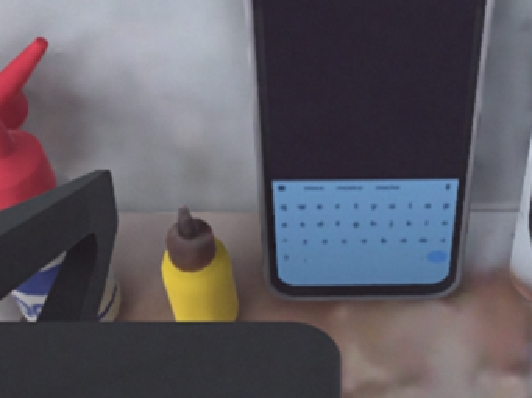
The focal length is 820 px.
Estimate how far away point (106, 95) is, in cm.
32.8
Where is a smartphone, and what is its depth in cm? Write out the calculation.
Pixel: (364, 13)
Endpoints: (251, 107), (481, 107)
Apparent size = 481 − 251 = 230 px
Real size ≈ 8.3 cm
Distance from the camera = focal length × real size ÷ apparent size = 820 × 8.3 ÷ 230 = 29.6 cm
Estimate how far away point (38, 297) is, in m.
0.30
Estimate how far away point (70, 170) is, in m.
0.36
